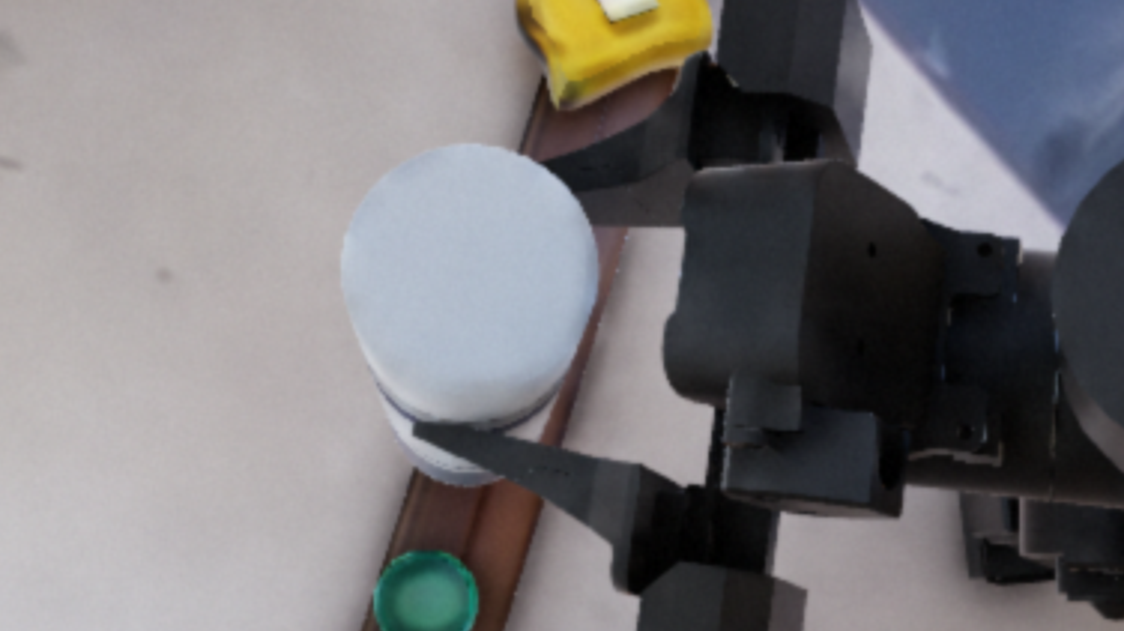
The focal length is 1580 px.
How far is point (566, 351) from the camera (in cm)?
35.0
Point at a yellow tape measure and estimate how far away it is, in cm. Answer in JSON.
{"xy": [623, 10], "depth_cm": 60.9}
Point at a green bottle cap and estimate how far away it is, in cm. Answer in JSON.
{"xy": [405, 602], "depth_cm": 59.1}
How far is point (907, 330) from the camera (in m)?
0.33
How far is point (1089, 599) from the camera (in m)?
0.49
